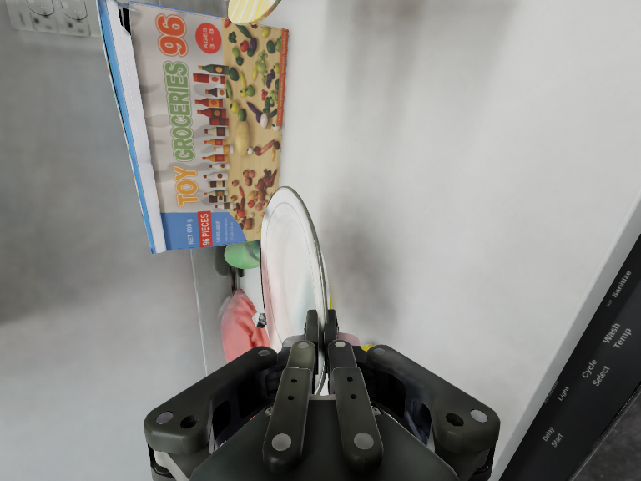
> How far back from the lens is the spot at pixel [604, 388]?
20.1 centimetres.
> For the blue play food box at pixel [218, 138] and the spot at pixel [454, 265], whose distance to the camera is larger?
The blue play food box at pixel [218, 138].
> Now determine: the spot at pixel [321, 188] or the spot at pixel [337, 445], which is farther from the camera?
The spot at pixel [321, 188].
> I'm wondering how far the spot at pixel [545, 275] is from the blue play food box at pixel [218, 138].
35.5 centimetres.
